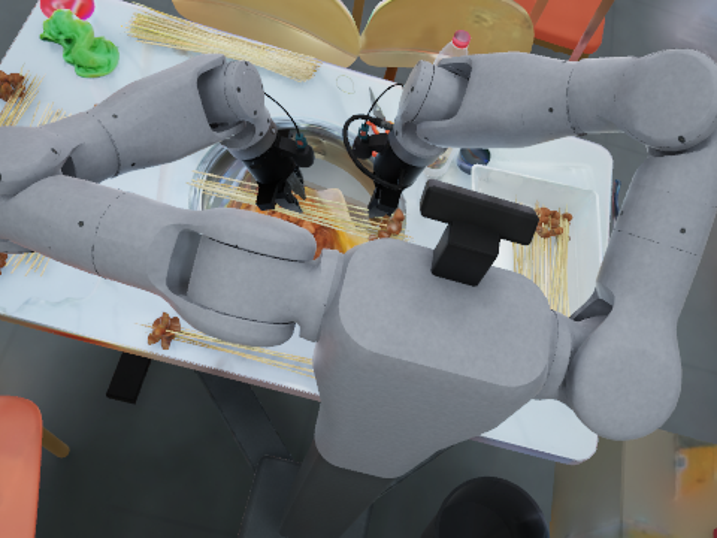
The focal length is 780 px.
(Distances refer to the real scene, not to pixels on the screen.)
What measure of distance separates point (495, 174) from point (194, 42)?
63.4 centimetres

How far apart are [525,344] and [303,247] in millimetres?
232

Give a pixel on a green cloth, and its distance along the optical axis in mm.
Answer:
(69, 27), 1483 mm

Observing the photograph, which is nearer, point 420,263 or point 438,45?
point 420,263

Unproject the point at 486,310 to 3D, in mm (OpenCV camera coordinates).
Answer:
(124, 40, 754)

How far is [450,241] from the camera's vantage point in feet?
2.33

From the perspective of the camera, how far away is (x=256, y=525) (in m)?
1.72

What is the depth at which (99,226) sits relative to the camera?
78.2 centimetres

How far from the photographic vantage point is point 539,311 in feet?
2.52

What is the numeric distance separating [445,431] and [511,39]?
3.886ft

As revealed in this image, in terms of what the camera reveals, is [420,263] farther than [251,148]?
No

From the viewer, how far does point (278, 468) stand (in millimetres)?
1785

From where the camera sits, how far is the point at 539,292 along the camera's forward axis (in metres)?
0.78

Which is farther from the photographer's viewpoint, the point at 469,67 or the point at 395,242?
the point at 469,67

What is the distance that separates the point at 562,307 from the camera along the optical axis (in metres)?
1.45

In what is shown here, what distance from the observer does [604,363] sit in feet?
2.48

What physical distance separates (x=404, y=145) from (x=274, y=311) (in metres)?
0.37

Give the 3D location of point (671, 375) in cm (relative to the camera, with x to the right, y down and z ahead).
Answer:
(31.0, 10.6, 76.1)
